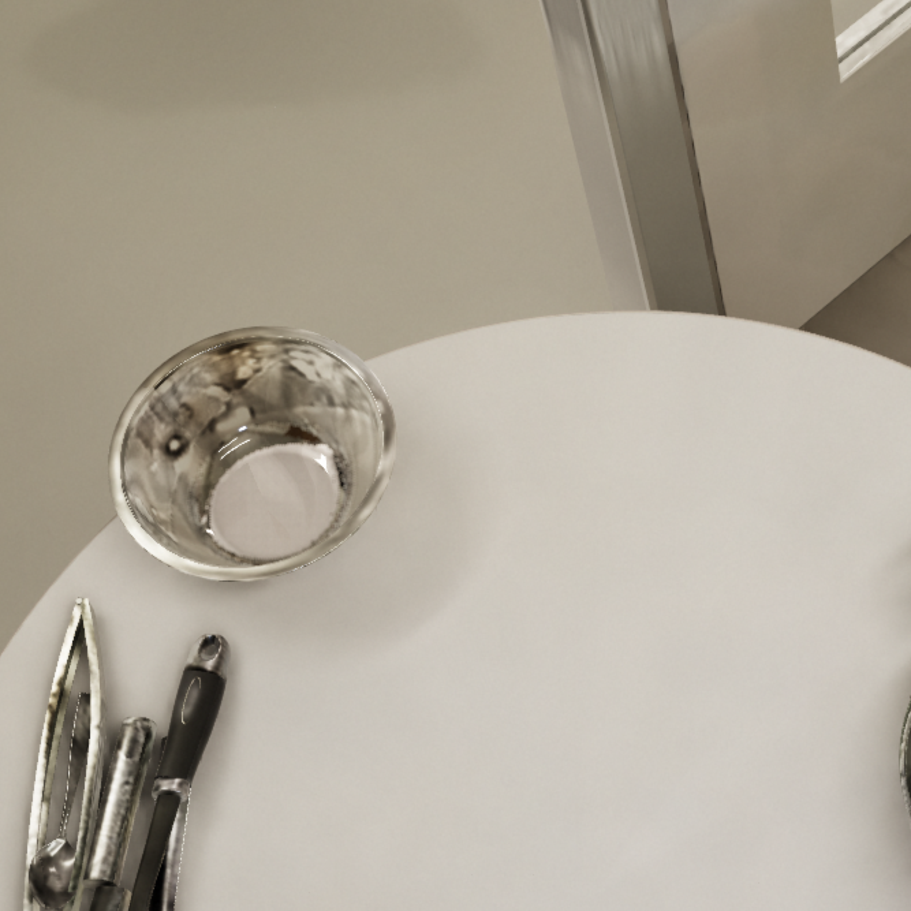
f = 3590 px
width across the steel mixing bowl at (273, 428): 0.20 m
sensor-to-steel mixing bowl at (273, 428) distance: 2.55 m
